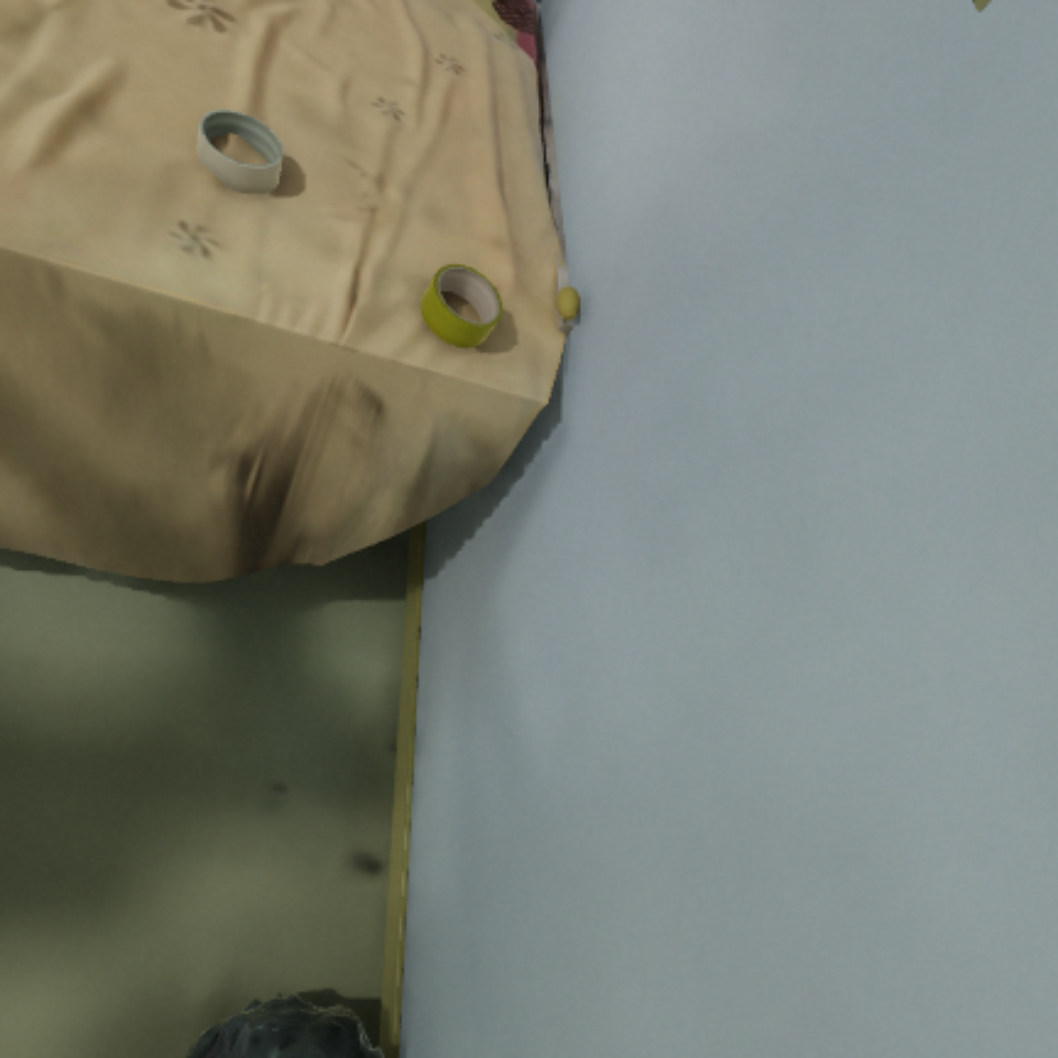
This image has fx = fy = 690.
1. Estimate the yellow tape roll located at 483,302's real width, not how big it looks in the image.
89mm
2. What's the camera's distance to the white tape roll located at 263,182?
777mm
